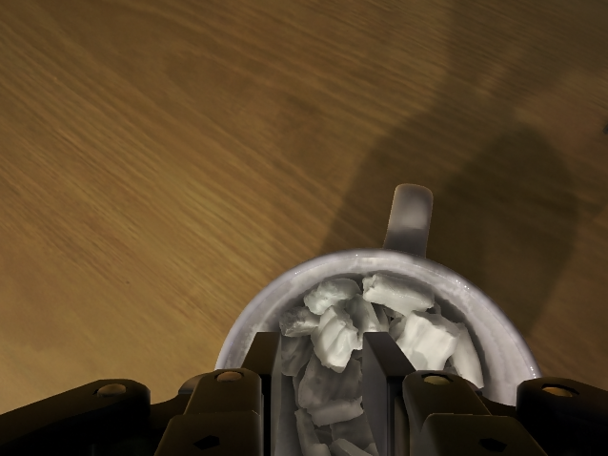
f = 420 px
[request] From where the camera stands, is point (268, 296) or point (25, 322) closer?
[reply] point (268, 296)
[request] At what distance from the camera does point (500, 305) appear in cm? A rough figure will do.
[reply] 23 centimeters
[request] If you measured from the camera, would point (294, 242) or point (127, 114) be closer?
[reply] point (294, 242)
